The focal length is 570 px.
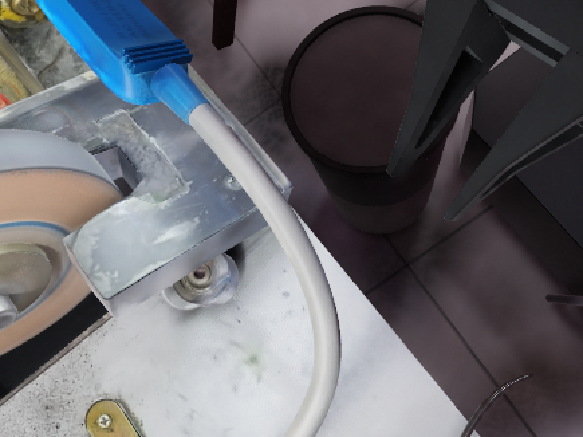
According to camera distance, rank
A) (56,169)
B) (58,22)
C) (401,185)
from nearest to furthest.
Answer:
(58,22), (56,169), (401,185)

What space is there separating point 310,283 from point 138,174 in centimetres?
13.1

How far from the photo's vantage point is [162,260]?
0.248m

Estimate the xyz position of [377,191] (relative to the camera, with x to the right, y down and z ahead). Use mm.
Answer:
(132, -42, 889)

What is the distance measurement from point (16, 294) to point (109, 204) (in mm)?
56

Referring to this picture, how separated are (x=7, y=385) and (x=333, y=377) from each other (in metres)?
0.284

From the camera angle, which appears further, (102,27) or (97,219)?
(97,219)

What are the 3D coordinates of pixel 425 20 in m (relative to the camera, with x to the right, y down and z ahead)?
(0.050, -0.074, 0.220)

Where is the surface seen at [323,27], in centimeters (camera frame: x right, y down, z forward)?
(4.7, -27.5, 84.9)

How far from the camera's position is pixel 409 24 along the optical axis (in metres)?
0.833

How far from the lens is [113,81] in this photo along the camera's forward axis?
0.187 meters

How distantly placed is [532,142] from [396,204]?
79.1 centimetres

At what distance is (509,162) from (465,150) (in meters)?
0.926

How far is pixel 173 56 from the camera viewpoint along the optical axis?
0.192 meters

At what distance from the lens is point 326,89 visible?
83.2 centimetres

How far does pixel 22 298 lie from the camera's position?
25.9 centimetres

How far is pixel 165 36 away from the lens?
0.654 feet

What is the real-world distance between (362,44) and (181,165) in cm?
62.6

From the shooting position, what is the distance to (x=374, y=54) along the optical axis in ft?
2.728

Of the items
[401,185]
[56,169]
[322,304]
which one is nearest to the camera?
[322,304]

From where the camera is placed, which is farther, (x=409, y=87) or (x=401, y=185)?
(x=401, y=185)

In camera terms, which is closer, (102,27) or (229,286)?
(102,27)

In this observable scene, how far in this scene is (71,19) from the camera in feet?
0.628
